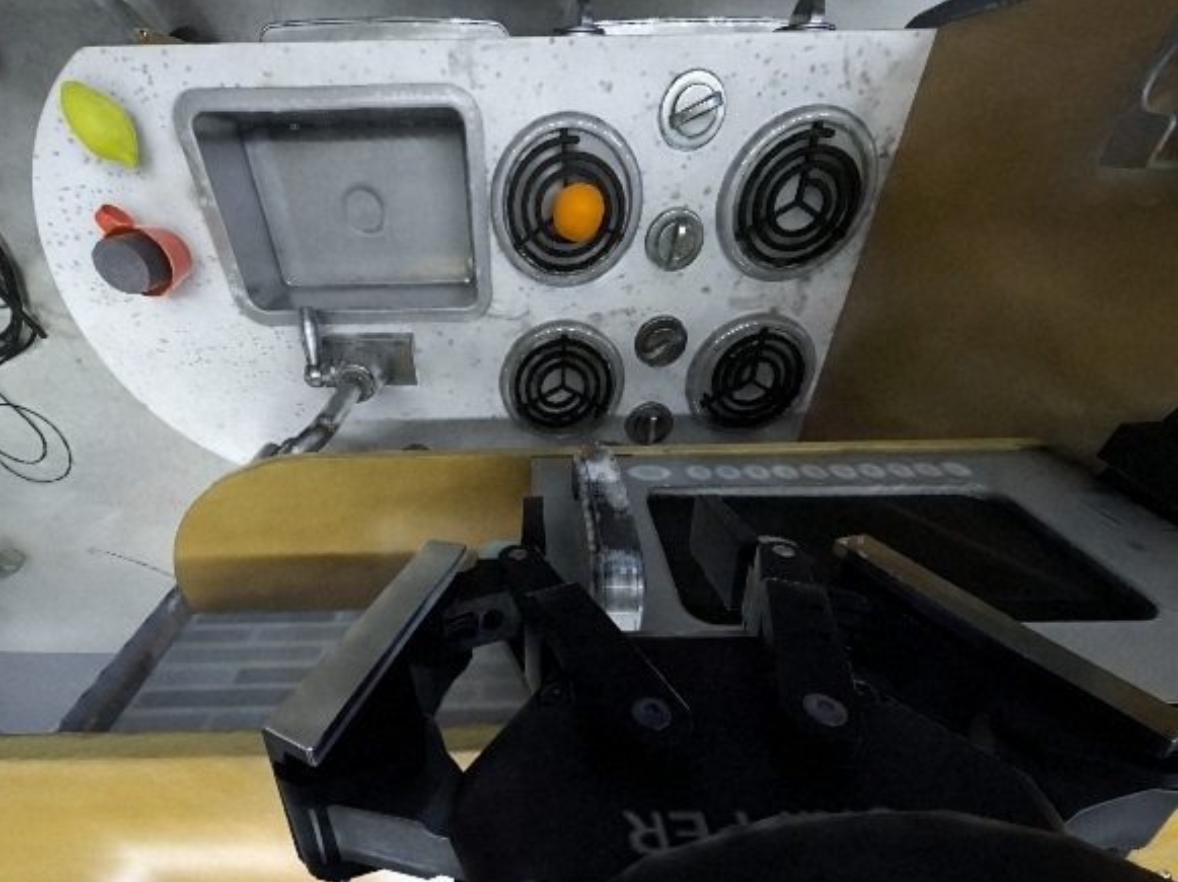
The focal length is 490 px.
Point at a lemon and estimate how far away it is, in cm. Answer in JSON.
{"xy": [98, 128], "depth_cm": 37.1}
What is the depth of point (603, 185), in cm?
41.1
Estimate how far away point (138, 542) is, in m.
1.390
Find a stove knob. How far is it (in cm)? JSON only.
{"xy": [686, 116], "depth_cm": 38.3}
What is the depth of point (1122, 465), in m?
0.242
